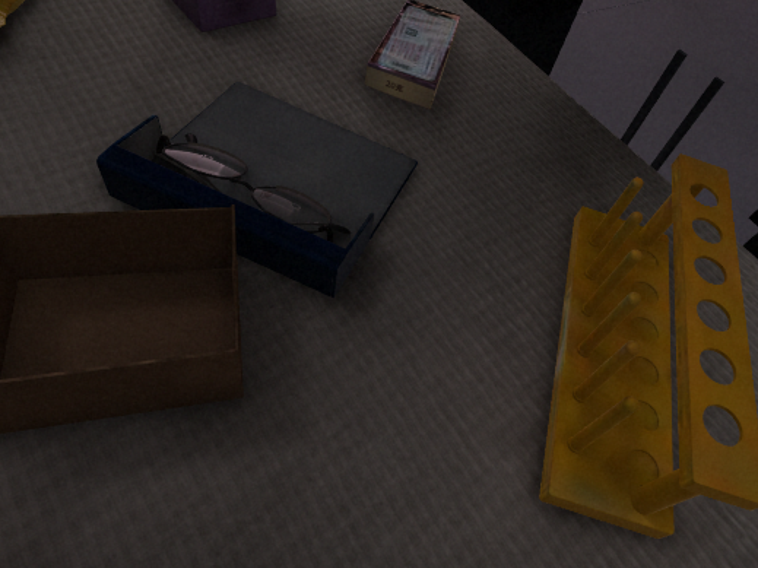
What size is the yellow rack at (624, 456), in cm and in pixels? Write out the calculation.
Actual size ≈ 20.1 cm
Edges: (617, 200), (658, 538)
Size in pixels = √((658 - 617)² + (538 - 200)²) = 340 px
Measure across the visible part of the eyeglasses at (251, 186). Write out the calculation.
Actual size ≈ 13.4 cm
Edges: (159, 140), (348, 235)
Size in pixels = √((348 - 159)² + (235 - 140)²) = 212 px
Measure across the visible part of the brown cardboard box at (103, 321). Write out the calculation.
Actual size ≈ 10.1 cm
Edges: (99, 211), (107, 417)
Size in pixels = √((107 - 99)² + (417 - 211)²) = 206 px
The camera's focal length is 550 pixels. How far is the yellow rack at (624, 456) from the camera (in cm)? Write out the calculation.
Depth = focal length · actual size / size in pixels = 550 · 20.1 / 340 = 32.5 cm
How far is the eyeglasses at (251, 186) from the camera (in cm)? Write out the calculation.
Depth = focal length · actual size / size in pixels = 550 · 13.4 / 212 = 34.8 cm
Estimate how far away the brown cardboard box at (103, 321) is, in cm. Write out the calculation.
Depth = focal length · actual size / size in pixels = 550 · 10.1 / 206 = 27.0 cm
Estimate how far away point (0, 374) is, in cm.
26.8
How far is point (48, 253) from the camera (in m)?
0.28
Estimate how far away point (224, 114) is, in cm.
39.8
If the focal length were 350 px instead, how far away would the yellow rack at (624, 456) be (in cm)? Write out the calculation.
Depth = focal length · actual size / size in pixels = 350 · 20.1 / 340 = 20.7 cm
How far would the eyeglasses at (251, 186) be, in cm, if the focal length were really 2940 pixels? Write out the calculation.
Depth = focal length · actual size / size in pixels = 2940 · 13.4 / 212 = 185.8 cm
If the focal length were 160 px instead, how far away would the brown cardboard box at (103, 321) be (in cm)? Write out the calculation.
Depth = focal length · actual size / size in pixels = 160 · 10.1 / 206 = 7.8 cm
